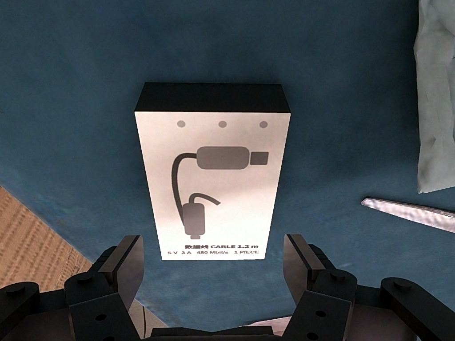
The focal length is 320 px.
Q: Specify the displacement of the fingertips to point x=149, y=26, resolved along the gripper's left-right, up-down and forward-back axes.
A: 1.1 inches left, 4.0 inches up, 0.3 inches forward
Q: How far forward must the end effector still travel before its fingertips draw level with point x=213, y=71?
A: About 0.7 inches
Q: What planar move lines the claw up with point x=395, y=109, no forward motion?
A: 3.8 inches right, 2.7 inches up
